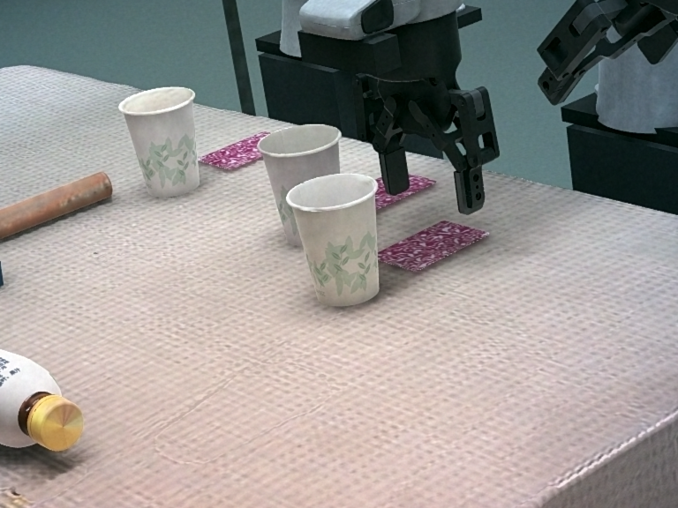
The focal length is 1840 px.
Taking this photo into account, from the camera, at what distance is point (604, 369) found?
1.284m

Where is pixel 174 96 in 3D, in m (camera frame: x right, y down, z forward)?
(-0.157, -0.150, 1.749)

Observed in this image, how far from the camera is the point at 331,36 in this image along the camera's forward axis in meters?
1.397

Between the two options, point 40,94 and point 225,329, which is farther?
point 40,94

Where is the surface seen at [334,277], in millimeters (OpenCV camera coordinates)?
(-4, 18, 1433)

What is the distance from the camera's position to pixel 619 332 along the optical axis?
4.380 feet

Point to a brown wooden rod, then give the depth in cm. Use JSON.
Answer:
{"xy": [74, 190], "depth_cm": 172.2}

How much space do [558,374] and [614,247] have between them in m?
0.217

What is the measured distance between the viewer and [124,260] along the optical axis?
1603mm

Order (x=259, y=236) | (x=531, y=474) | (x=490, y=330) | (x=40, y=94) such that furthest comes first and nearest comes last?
(x=40, y=94) > (x=259, y=236) > (x=490, y=330) > (x=531, y=474)

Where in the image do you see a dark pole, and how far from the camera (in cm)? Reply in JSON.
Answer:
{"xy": [237, 53], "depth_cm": 292.5}

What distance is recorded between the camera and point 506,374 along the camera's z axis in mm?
1300

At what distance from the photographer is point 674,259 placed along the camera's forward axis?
1.436 metres

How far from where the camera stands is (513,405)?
49.47 inches

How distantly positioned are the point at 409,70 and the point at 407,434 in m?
0.327

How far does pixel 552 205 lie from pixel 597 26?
1.508ft

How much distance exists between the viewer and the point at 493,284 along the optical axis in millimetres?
1443

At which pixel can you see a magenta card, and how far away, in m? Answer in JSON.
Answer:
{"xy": [227, 155], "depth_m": 1.807}

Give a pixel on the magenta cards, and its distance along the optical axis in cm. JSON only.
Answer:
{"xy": [442, 243], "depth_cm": 152.5}

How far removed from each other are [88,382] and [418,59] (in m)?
0.355

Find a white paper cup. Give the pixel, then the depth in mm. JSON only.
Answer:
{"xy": [335, 235], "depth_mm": 1414}

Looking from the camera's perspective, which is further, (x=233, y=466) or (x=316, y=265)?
(x=316, y=265)
